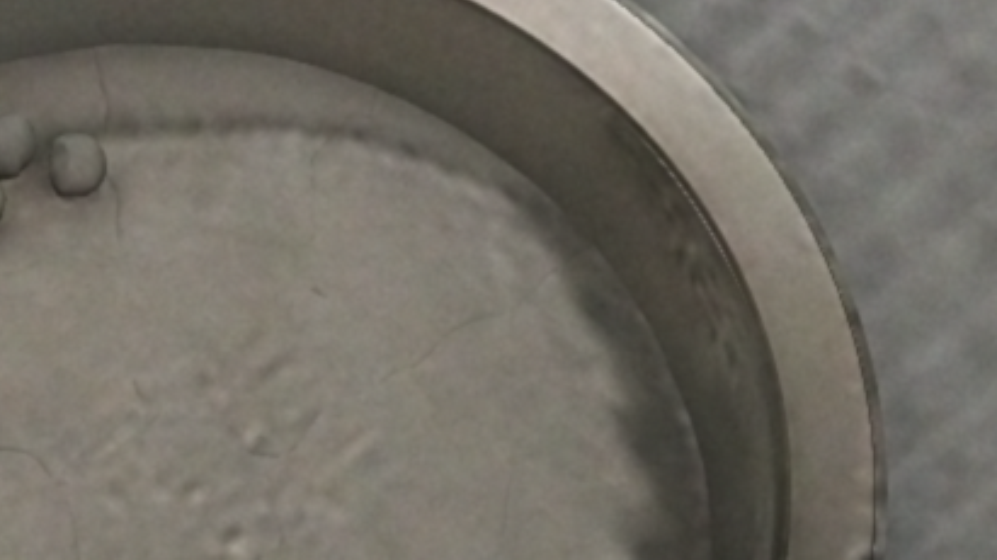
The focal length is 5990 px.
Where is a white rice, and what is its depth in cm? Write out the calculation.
Position in the image: (137, 515)
Edge pixels: (63, 486), (281, 486)
Apparent span = 281 - 63 = 218 px
True span ≈ 2.2 cm
Depth = focal length × true span / apparent span = 5990 × 2.2 / 218 = 60.4 cm
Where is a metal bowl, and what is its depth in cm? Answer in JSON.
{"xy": [709, 280], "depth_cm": 60.0}
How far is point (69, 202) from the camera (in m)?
0.615
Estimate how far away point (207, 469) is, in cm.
59.8
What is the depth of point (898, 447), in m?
0.626
